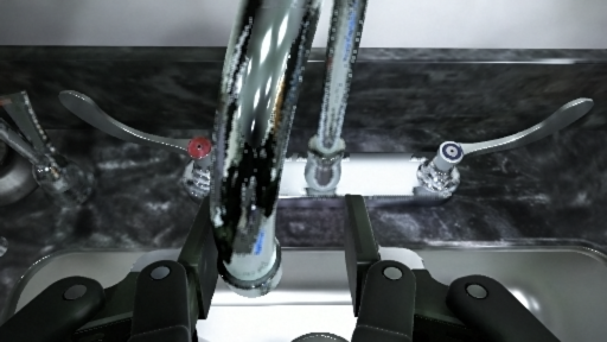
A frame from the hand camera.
Q1. Would moving the gripper 400mm in its pointing direction leave it still before the faucet handle at pixel [89, 114]? Return a boolean.
A1. false

Q2. Sideways and up-down adjustment to point the claw at point [426, 215] (mm)?
A2. right 120mm / down 125mm

Q3. need to line up on point [569, 261], how much each way
Answer in mm.
A3. right 268mm / down 178mm

Q4. fingertips—point [14, 195] distance (mm)?
A4. 332mm

Q5. How far must you still advance to be level with point [426, 215] (mm)?
A5. 187mm

Q6. how far away is point [569, 261] from the camera in this shot
Answer in mm.
A6. 394mm

Q7. Should the TCP slide left or right to align with the faucet handle at pixel [89, 114]?
A7. left

